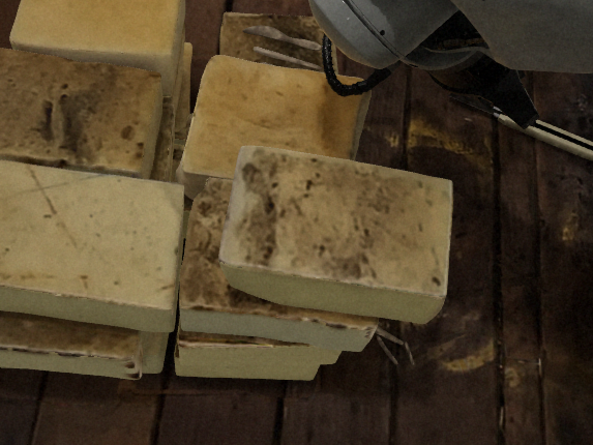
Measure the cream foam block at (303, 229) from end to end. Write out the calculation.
Actual size ≈ 14.6 cm
Edge pixels: (225, 217), (448, 253)
Size in pixels = sqrt((448 - 225)^2 + (253 - 217)^2) = 226 px
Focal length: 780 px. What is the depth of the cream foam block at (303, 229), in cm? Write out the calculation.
Distance from the camera = focal length * actual size / size in pixels = 780 * 14.6 / 226 = 50.4 cm
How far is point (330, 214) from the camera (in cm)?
50.8
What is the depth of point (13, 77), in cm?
56.9
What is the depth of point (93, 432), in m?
0.620
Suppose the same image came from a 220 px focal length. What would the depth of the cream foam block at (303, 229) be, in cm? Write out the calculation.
Distance from the camera = focal length * actual size / size in pixels = 220 * 14.6 / 226 = 14.2 cm
